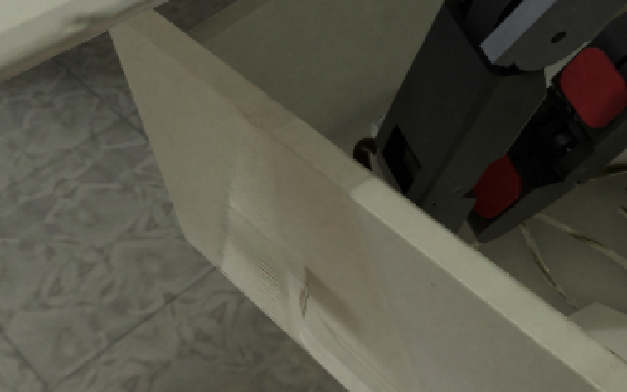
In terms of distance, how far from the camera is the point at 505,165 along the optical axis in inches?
16.77

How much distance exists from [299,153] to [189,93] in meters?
0.084

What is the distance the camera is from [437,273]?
1.079 ft

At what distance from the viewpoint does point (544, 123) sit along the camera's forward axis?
0.431 m

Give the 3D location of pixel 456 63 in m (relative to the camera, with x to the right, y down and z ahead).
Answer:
(0.053, -0.049, 0.320)

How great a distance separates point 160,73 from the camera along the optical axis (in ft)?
1.436

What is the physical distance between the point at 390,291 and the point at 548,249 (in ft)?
0.535

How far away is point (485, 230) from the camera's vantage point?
1.432 ft

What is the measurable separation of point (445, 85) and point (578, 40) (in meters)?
0.052

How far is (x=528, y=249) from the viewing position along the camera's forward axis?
0.503 m

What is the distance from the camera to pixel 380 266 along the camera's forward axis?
367 millimetres

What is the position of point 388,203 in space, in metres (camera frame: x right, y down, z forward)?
(0.030, 0.003, 0.344)

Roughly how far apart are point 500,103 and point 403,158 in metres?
0.076

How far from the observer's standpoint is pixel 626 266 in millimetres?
485

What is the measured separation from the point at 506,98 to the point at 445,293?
0.255 ft

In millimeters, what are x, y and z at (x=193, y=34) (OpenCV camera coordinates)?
(-63, -85, 458)

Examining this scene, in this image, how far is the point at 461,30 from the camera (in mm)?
313
